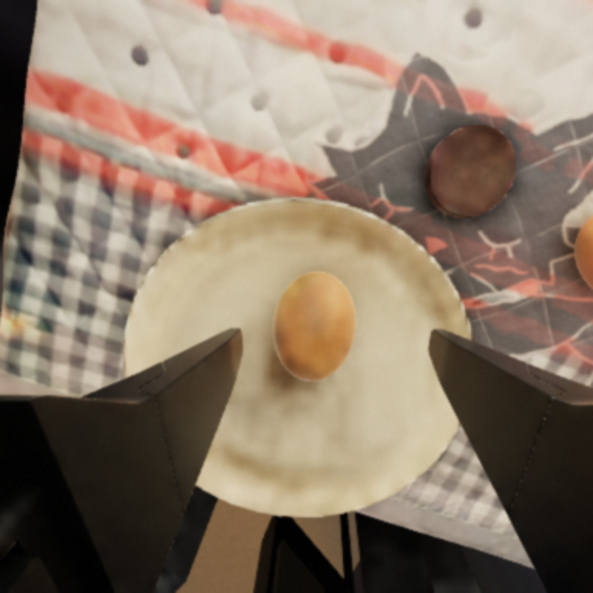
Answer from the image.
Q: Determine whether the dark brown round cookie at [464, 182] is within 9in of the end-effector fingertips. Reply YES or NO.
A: YES
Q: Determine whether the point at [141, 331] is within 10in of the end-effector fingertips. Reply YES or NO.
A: YES
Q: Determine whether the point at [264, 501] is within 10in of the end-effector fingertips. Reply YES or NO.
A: YES
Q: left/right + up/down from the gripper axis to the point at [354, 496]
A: 0.7in to the right; 5.1in down
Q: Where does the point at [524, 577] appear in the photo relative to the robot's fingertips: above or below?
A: below
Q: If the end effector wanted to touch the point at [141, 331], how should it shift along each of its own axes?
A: 4.2in to the left; 0.7in down; 1.7in forward
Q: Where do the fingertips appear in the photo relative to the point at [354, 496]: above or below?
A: above
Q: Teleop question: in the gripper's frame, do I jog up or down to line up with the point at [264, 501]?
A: down
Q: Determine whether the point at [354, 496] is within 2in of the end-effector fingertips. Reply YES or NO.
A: NO
